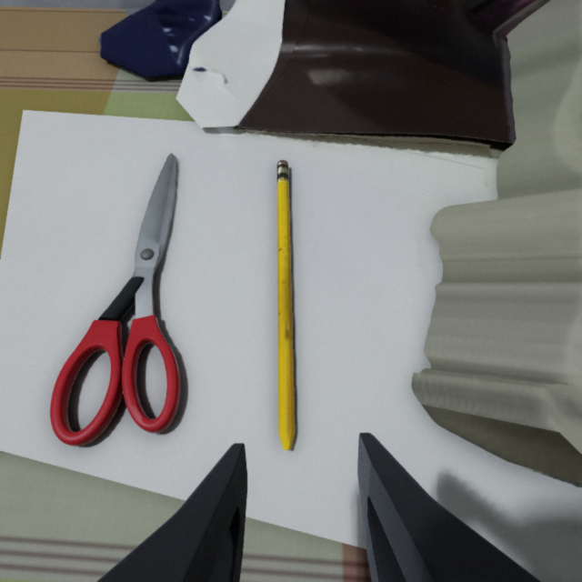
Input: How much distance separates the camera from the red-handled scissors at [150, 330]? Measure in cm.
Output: 21.6 cm
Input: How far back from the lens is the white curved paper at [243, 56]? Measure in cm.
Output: 30.3 cm
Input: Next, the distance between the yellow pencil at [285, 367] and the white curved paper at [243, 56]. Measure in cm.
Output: 23.4 cm
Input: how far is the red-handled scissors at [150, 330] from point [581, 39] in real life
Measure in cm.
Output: 31.6 cm
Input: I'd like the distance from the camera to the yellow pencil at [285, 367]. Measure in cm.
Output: 20.6 cm
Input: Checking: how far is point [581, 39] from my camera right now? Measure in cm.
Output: 25.9 cm
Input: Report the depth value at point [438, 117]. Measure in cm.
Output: 28.5 cm
